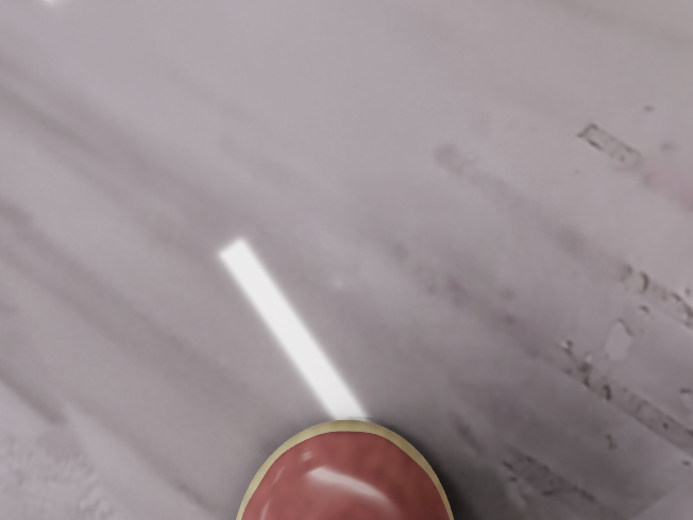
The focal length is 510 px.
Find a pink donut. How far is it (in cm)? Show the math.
Pixel: (325, 498)
Edges: (242, 500), (448, 500)
Span in pixels = 448 - 242 = 206 px
True span ≈ 7.6 cm
Distance from the camera = focal length · true span / span in pixels = 510 · 7.6 / 206 = 18.8 cm
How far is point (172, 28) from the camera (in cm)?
23.2
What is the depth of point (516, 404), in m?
0.212
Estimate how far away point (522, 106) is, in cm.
22.7
